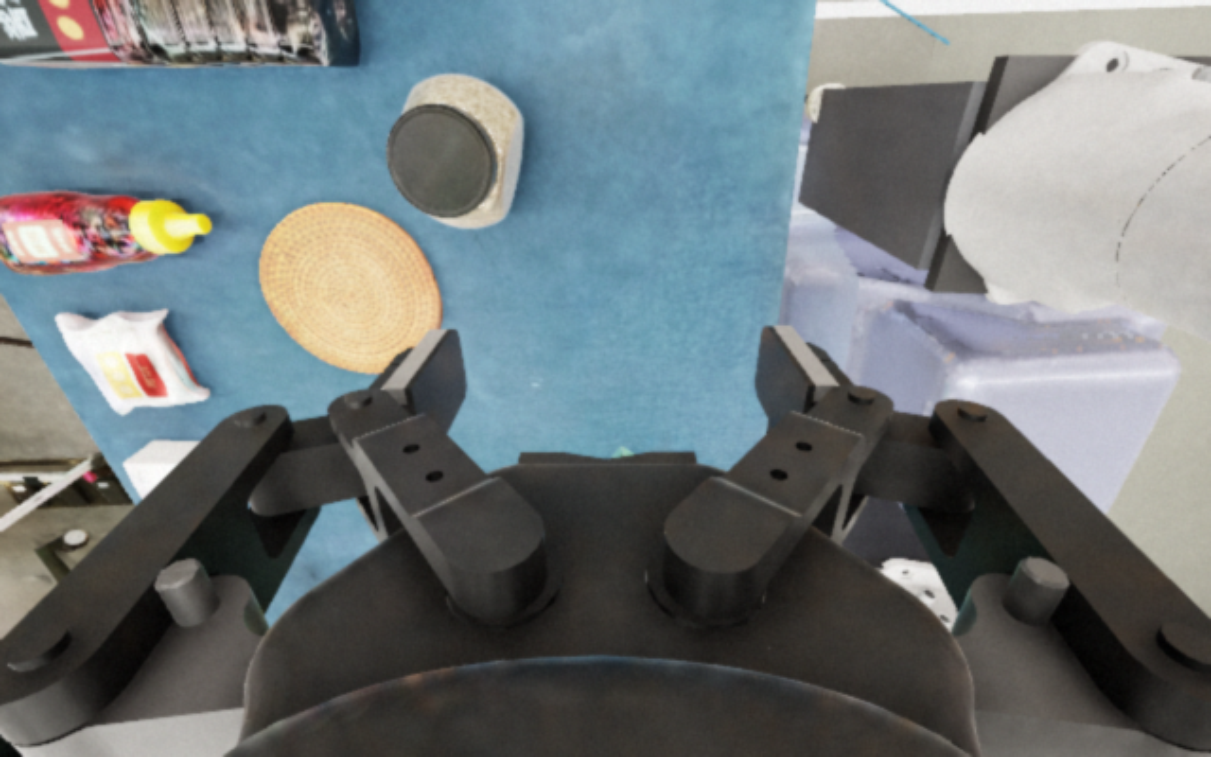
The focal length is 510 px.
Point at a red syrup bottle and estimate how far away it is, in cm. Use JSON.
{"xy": [38, 224], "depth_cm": 38.7}
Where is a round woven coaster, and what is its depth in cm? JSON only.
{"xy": [351, 273], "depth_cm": 44.4}
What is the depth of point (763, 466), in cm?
7.6
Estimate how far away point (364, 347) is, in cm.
47.8
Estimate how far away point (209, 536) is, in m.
0.076
